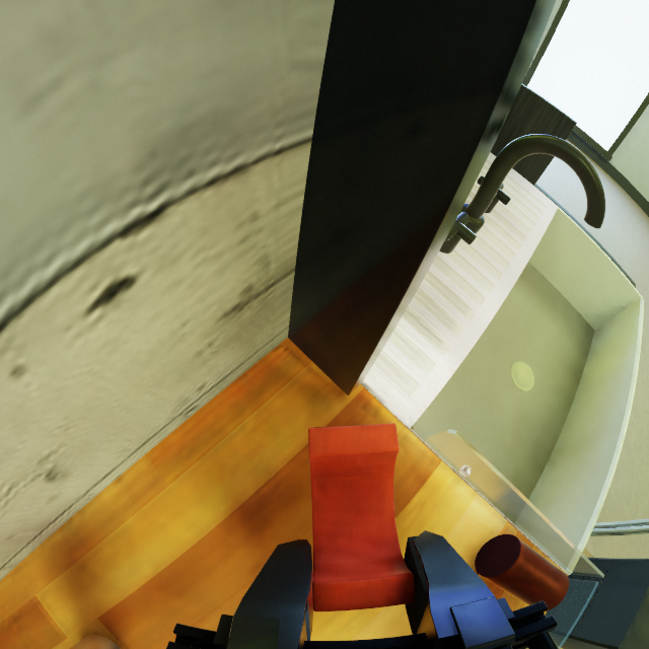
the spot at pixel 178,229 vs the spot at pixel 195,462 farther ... The spot at pixel 195,462
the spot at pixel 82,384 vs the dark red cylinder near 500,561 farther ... The dark red cylinder near 500,561
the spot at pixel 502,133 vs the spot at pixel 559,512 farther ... The spot at pixel 502,133
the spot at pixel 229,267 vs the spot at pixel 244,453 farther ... The spot at pixel 244,453
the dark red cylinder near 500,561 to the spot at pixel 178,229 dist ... 19.3 centimetres
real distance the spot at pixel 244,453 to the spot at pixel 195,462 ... 2.5 centimetres
